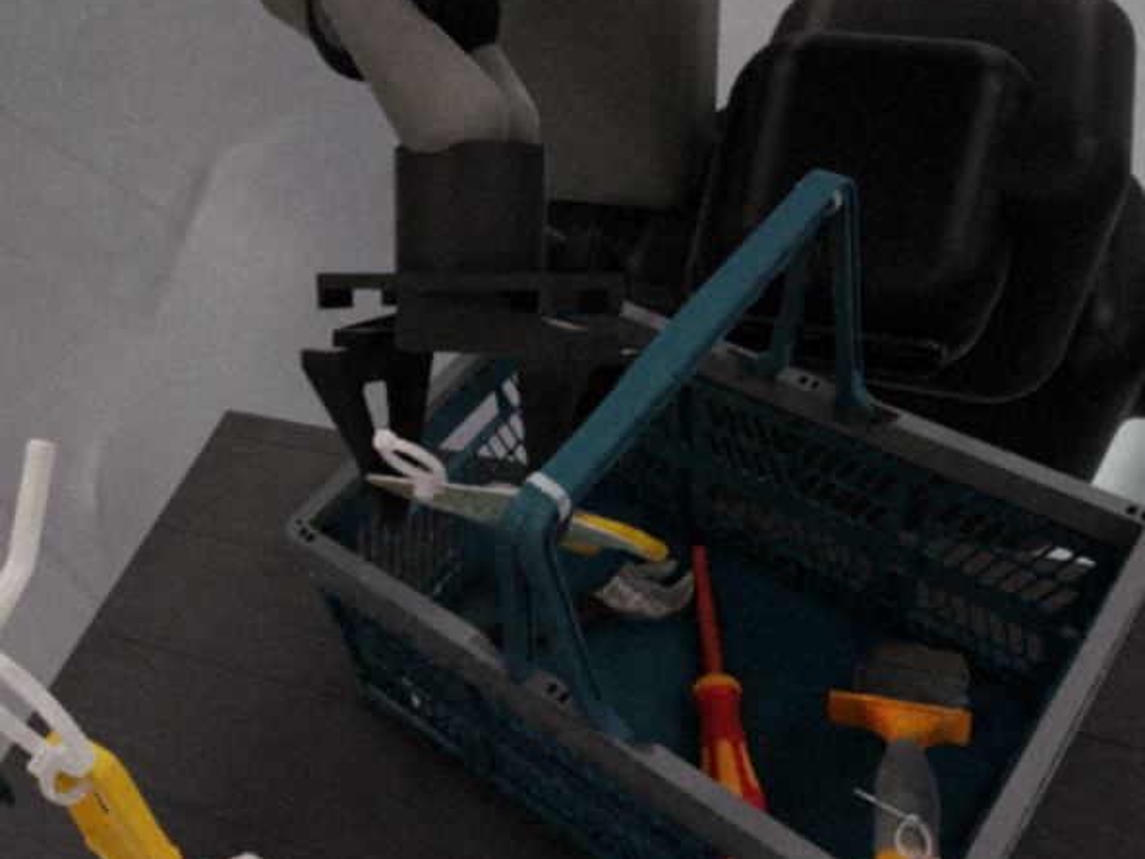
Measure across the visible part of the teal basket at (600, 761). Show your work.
Physical span ≈ 25.6 cm
Edge pixels: (537, 824), (948, 429)
Span in pixels = √((948 - 537)² + (824 - 429)²) = 570 px
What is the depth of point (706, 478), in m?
0.561
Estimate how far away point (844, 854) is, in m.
0.482
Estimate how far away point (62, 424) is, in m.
2.024
